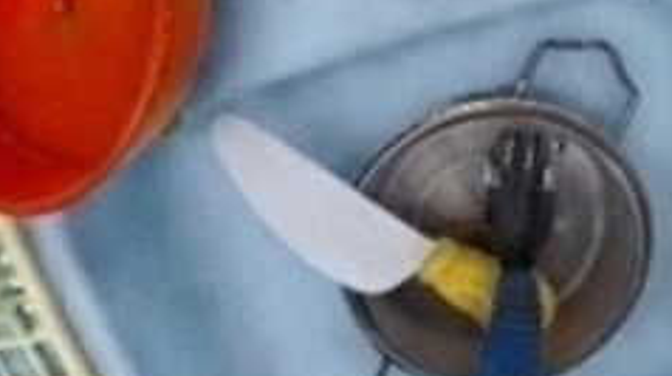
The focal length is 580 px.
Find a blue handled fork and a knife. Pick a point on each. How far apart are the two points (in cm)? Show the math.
Blue handled fork: at (518, 323), depth ≈ 17.3 cm
Knife: at (300, 219), depth ≈ 16.2 cm
Difference in the image plane ≈ 7.2 cm
Depth difference = 17.3 - 16.2 = 1.1 cm
Distance = √(difference in the image plane² + depth difference²) = √(7.2² + 1.1²) = 7.3 cm
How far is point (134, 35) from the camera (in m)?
0.122
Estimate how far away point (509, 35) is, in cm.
18.6
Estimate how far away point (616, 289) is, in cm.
18.7
